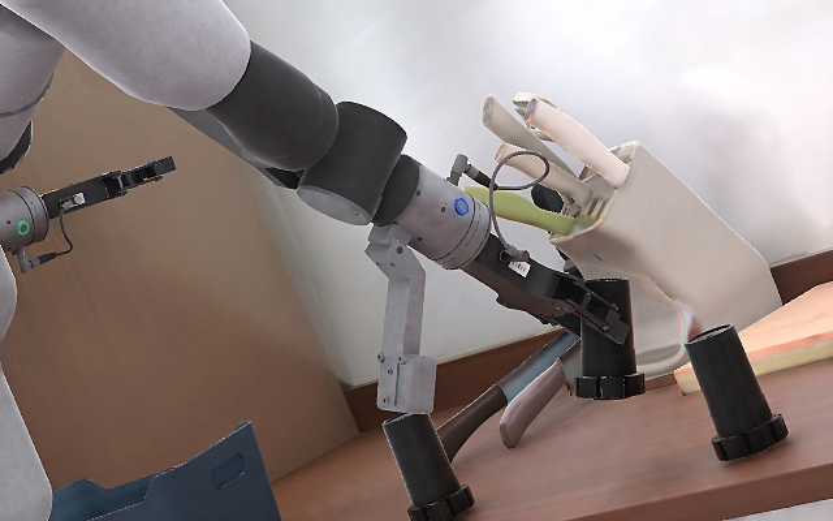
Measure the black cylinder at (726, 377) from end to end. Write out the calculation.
Actual size ≈ 8.3 cm
Opposite edges: (707, 330), (747, 430)
Size in pixels = √((747 - 707)² + (430 - 330)²) = 108 px
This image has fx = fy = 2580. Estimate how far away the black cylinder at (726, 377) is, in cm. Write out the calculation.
Depth = focal length · actual size / size in pixels = 2580 · 8.3 / 108 = 198.3 cm
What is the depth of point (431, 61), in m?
2.710
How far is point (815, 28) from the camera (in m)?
2.390
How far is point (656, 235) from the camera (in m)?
2.361
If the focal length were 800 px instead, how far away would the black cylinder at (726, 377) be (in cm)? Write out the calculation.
Depth = focal length · actual size / size in pixels = 800 · 8.3 / 108 = 61.5 cm
